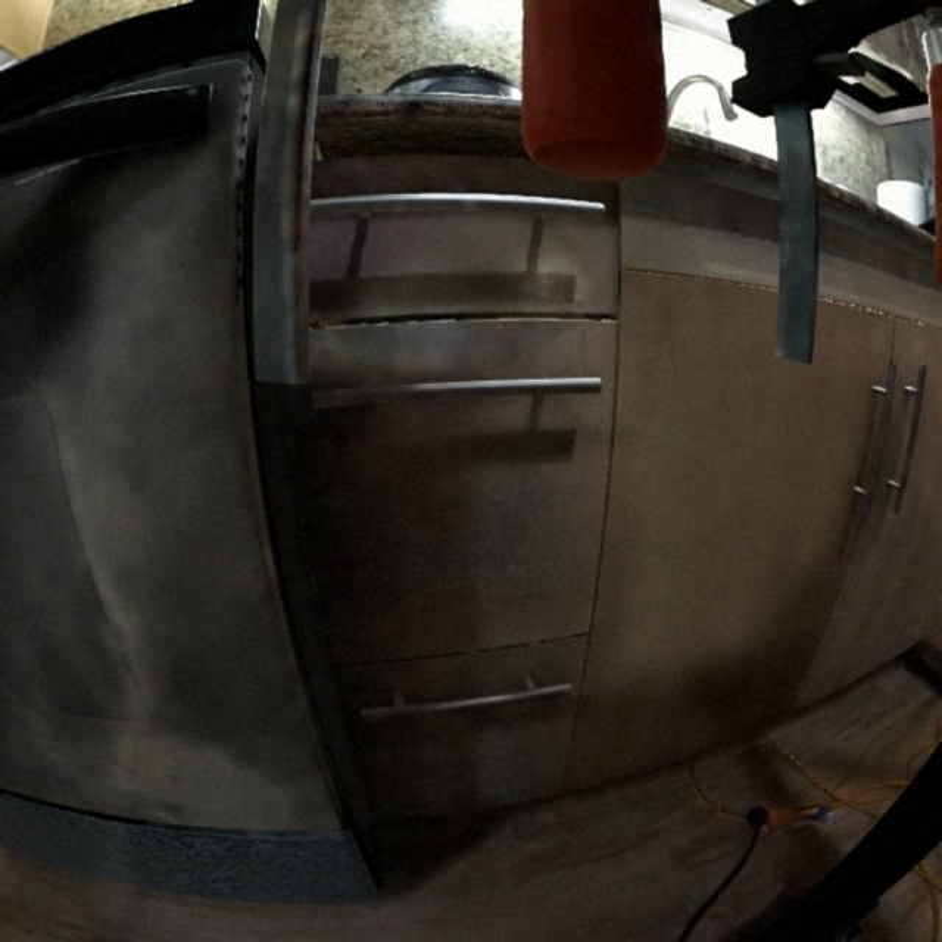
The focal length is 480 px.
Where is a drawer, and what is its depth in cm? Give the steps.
Pixel: (487, 520)
Edge pixels: (301, 497), (607, 476)
Apparent size = √((607 - 301)² + (497 - 476)²) = 307 px
True size ≈ 24.8 cm
Depth = focal length · true size / apparent size = 480 · 24.8 / 307 = 38.8 cm
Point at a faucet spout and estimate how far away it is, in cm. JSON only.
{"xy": [730, 117], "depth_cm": 59.5}
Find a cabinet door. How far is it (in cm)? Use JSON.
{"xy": [726, 555], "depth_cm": 44.9}
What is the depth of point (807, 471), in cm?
43.7
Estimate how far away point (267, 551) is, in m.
0.275
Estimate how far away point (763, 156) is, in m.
0.291
